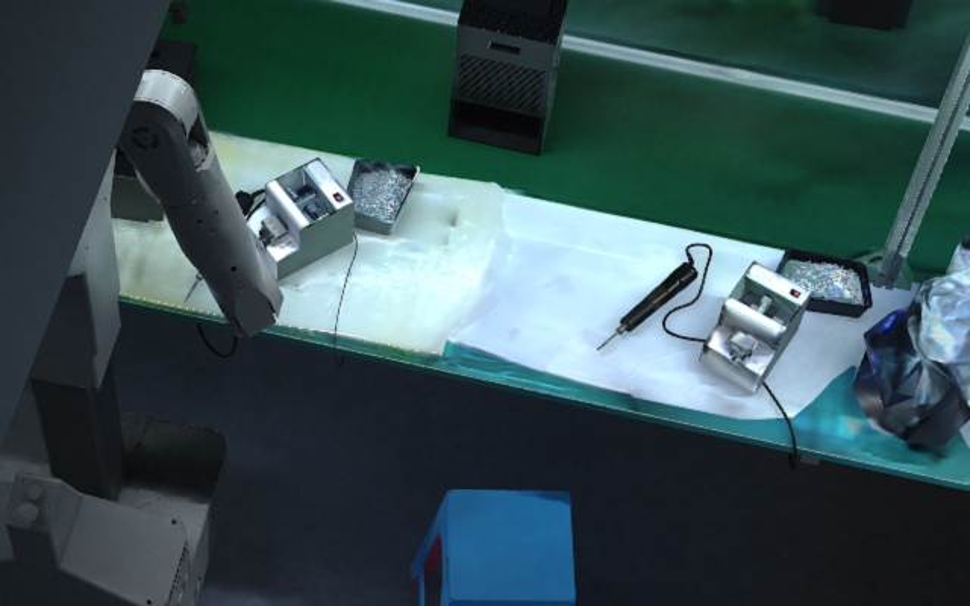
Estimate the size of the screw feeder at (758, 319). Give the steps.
Physical size ≈ 21.9 cm
Endpoints: (727, 376), (783, 275)
Size in the image = √((783 − 727)² + (376 − 275)²) = 115 px
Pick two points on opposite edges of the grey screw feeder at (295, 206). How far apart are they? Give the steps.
Physical size ≈ 18.2 cm
Endpoints: (280, 177), (322, 258)
Size in the image = √((322 − 280)² + (258 − 177)²) = 91 px
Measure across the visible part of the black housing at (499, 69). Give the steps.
Physical size ≈ 20.5 cm
Endpoints: (453, 63), (556, 78)
Size in the image = √((556 − 453)² + (78 − 63)²) = 104 px
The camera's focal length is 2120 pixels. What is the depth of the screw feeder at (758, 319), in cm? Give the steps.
Depth = focal length × physical size ÷ size in the image = 2120 × 21.9 ÷ 115 = 403.7 cm
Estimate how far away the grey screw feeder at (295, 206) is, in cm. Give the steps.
Depth = focal length × physical size ÷ size in the image = 2120 × 18.2 ÷ 91 = 424.0 cm
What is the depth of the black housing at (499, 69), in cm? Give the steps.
Depth = focal length × physical size ÷ size in the image = 2120 × 20.5 ÷ 104 = 417.9 cm
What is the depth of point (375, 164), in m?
4.21
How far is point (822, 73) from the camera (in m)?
4.53
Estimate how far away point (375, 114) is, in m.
4.39
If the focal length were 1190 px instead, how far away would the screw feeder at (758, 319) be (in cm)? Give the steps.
Depth = focal length × physical size ÷ size in the image = 1190 × 21.9 ÷ 115 = 226.6 cm
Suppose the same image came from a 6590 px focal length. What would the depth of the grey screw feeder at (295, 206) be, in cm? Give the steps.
Depth = focal length × physical size ÷ size in the image = 6590 × 18.2 ÷ 91 = 1318.0 cm
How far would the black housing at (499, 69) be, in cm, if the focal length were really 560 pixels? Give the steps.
Depth = focal length × physical size ÷ size in the image = 560 × 20.5 ÷ 104 = 110.4 cm
